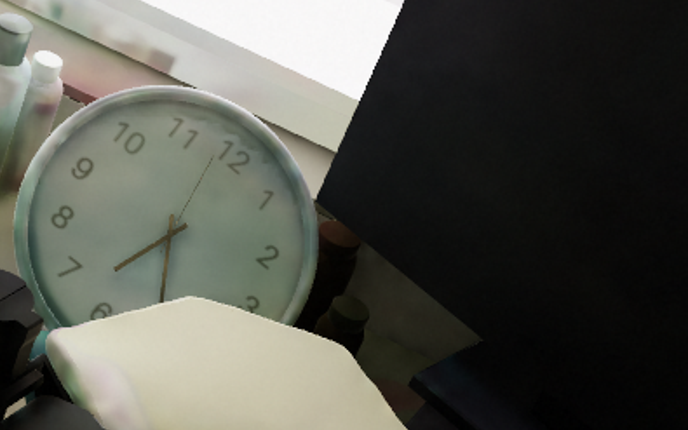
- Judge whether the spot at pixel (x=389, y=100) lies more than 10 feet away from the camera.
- nope
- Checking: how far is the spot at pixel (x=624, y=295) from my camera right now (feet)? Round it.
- 5 feet
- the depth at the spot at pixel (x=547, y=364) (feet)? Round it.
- 6 feet
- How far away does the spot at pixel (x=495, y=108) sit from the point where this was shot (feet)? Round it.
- 6 feet
